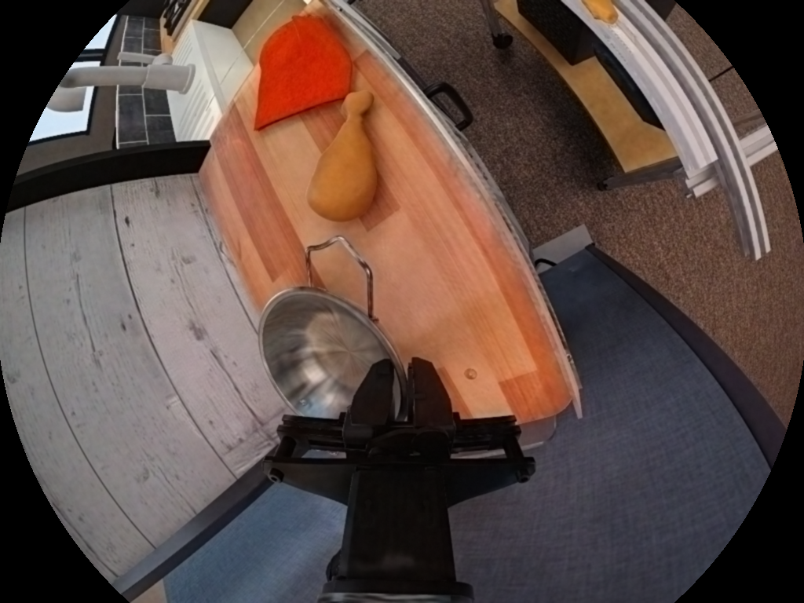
How far apart sideways are the gripper tips and the orange cloth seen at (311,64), and in what direction (m)? Roughly is fine.
left by 0.07
how far left-right is the chicken leg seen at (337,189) relative to the hand
I need it in m. Roughly is fine.
left by 0.04
How much farther forward along the gripper's axis is the orange cloth than the fingertips (m)? Roughly is fine. Just the number.
0.08
Find how much the chicken leg is above or below the end effector axis, per the wrist camera. I need it in m. Roughly is fine.
up by 0.10
